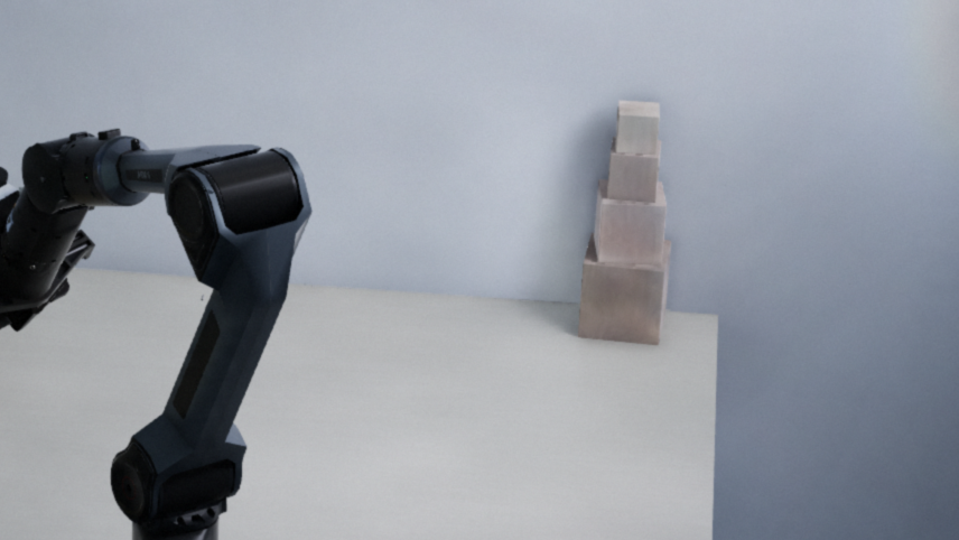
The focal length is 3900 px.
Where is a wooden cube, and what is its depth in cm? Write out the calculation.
Pixel: (624, 289)
Edges: (581, 285), (666, 293)
Span in the image = √((666 − 581)² + (293 − 285)²) = 85 px
Real span ≈ 8.5 cm
Distance = focal length × real span ÷ span in the image = 3900 × 8.5 ÷ 85 = 390.0 cm
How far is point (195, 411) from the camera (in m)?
3.136
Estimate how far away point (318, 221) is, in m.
3.932
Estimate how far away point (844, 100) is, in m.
3.834
